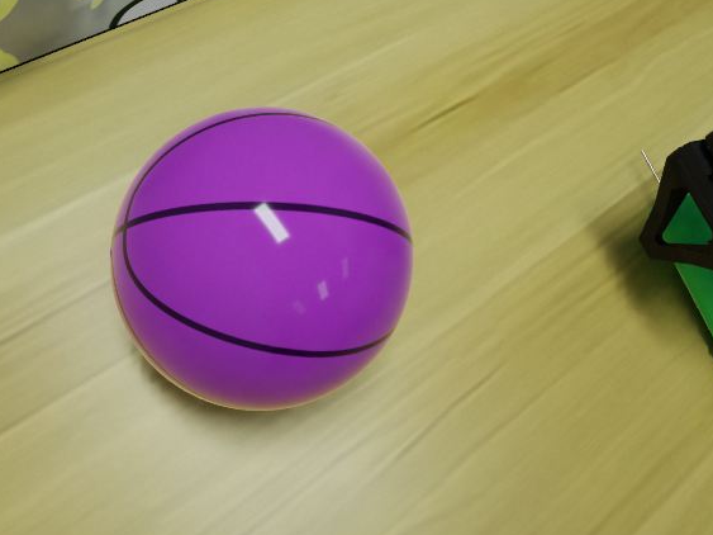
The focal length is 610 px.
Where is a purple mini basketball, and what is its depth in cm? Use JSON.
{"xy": [260, 247], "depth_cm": 20.8}
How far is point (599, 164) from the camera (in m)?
0.410
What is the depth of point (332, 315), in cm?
21.6
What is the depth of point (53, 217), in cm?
32.8
